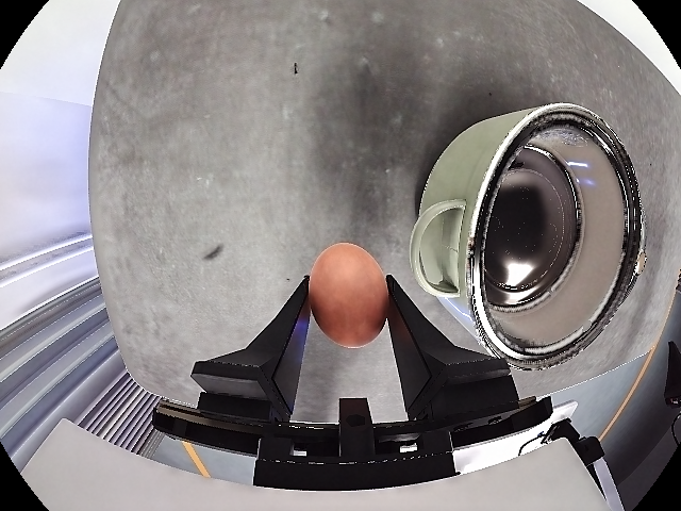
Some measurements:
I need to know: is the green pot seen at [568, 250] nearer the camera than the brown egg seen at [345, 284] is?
no
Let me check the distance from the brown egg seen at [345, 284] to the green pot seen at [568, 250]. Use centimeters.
roughly 31.0 cm
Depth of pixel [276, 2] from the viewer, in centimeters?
roughly 21.7 cm
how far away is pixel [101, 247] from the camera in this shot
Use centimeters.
roughly 29.8 cm
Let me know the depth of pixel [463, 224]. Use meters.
roughly 0.166 m
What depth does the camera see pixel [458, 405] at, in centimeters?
roughly 7.2 cm
